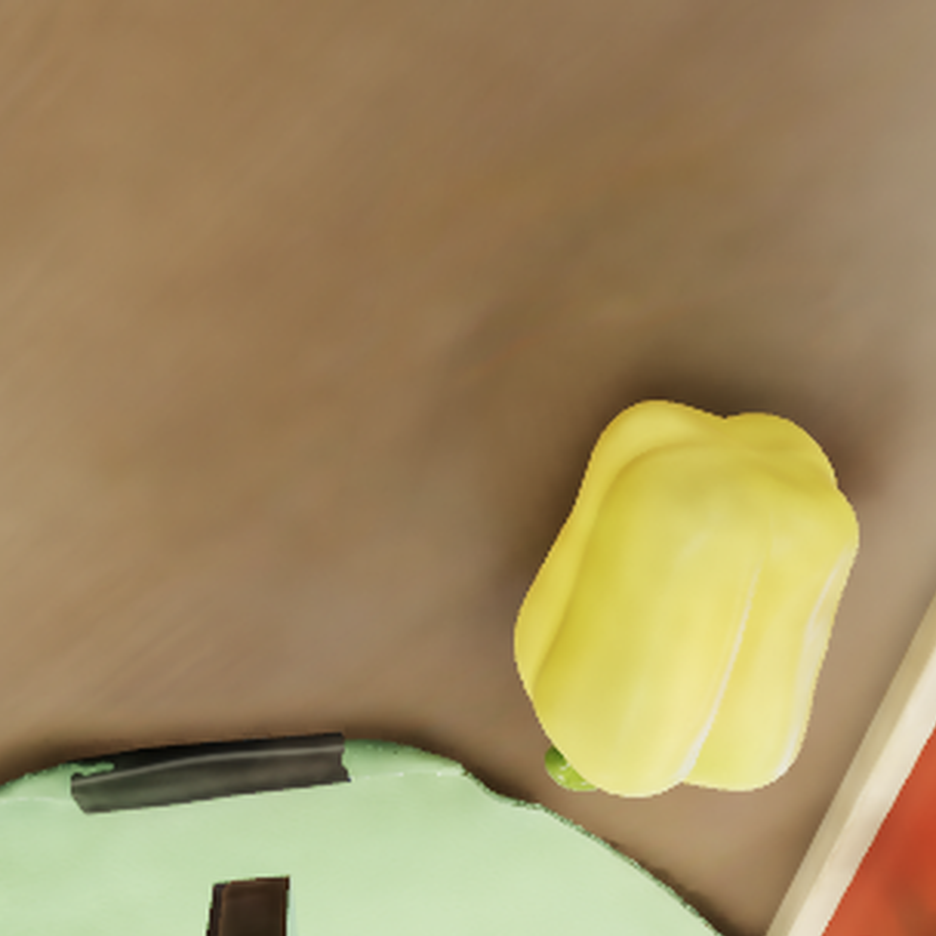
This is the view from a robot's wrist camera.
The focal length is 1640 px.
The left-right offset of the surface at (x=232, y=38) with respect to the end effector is five centimetres left.
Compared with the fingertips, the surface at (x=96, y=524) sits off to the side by seven centimetres left.
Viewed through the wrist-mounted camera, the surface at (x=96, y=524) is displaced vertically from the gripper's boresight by one centimetre up.
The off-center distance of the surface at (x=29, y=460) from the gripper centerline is eight centimetres left.
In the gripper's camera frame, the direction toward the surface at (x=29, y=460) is up.
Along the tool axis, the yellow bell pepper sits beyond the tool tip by eight centimetres.
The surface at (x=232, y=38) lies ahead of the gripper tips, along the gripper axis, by seven centimetres.
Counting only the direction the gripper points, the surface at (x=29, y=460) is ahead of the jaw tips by ten centimetres.
